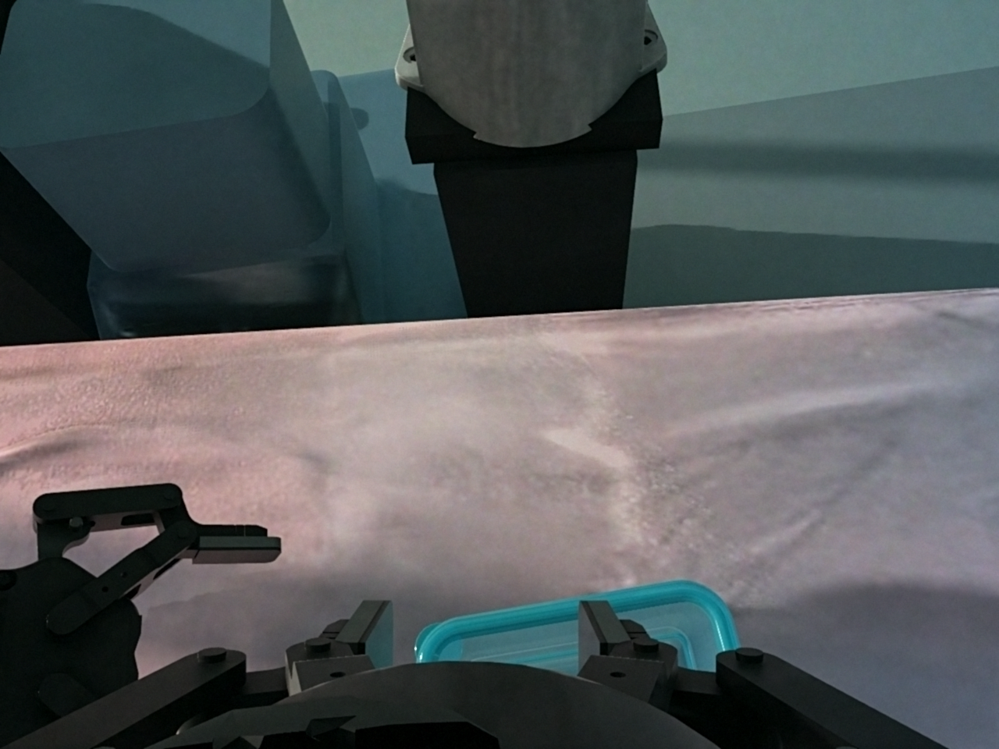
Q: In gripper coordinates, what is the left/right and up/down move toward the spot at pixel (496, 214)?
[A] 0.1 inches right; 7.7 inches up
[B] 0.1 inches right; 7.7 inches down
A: A
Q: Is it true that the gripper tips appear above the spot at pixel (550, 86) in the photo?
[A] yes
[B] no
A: B
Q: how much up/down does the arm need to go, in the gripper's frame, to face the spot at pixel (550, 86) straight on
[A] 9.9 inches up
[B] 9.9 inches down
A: A
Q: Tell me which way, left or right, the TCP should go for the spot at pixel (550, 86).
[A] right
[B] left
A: A
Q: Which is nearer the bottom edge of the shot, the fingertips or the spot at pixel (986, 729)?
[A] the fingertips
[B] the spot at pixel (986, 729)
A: B
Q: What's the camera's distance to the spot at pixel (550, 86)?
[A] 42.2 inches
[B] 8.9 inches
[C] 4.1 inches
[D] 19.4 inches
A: D
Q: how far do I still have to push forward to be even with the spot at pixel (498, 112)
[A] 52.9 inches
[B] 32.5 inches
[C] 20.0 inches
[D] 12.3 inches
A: D
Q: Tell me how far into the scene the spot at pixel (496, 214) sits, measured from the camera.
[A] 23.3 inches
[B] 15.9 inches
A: A
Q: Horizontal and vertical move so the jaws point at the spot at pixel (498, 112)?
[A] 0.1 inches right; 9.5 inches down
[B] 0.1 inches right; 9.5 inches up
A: B
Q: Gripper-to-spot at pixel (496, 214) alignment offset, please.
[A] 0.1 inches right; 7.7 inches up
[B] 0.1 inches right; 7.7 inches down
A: A
